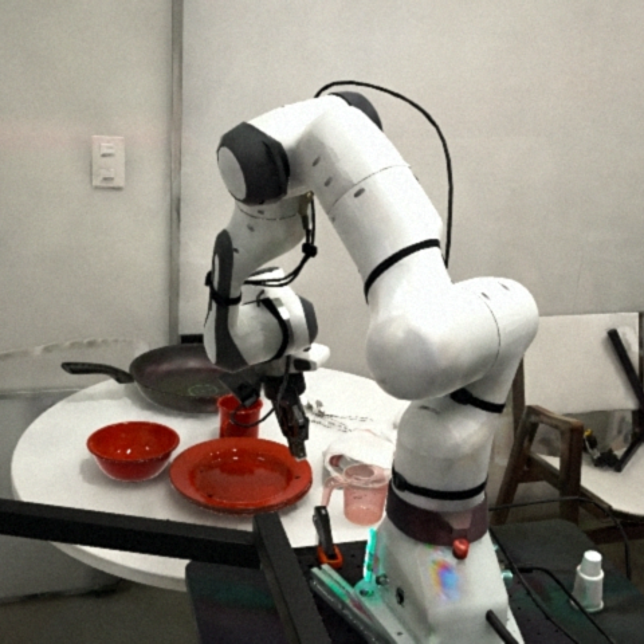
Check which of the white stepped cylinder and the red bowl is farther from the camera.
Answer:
The red bowl.
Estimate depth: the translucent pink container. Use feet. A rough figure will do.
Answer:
5 ft.
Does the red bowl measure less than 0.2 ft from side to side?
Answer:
No.
